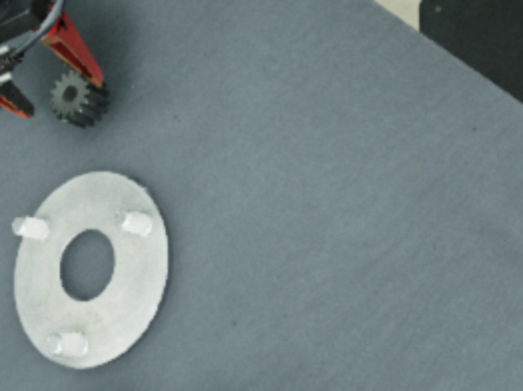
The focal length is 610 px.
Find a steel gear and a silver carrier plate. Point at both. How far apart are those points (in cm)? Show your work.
Steel gear: pixel (74, 98), depth ~ 47.5 cm
Silver carrier plate: pixel (52, 300), depth ~ 44.5 cm
Offset across the image ~ 14.7 cm
Depth offset = 47.5 - 44.5 = 3.0 cm
Total distance = sqrt(offset across the image**2 + depth offset**2) = sqrt(14.7**2 + 3.0**2) = 15.0 cm
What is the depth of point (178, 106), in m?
0.458
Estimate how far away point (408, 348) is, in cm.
33.3
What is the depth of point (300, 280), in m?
0.373
